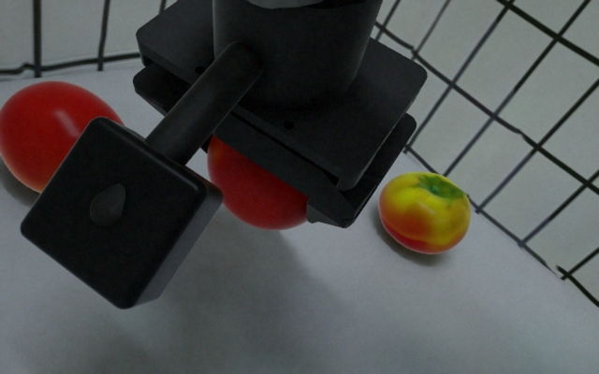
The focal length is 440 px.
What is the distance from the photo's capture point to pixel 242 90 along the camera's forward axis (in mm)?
139

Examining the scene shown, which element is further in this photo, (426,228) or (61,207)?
(426,228)

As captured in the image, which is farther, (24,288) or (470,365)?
(470,365)

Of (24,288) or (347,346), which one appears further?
(347,346)

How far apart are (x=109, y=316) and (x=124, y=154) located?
0.133m

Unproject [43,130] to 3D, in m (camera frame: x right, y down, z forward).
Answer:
(-0.131, -0.029, 0.226)

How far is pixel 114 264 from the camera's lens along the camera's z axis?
11.9 cm

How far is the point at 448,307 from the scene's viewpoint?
0.333m

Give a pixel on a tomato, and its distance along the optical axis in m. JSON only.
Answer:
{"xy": [414, 196], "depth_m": 0.340}

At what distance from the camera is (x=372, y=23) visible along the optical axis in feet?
0.471

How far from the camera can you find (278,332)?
10.07 inches

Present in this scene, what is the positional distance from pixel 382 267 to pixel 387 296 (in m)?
0.027

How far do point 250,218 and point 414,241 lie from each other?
156mm

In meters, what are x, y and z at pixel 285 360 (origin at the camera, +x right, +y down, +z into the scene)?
(-0.008, 0.096, 0.244)

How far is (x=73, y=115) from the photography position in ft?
0.766

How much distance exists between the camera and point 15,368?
7.44 inches

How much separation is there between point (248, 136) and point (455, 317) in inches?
9.37

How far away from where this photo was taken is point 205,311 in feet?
0.808
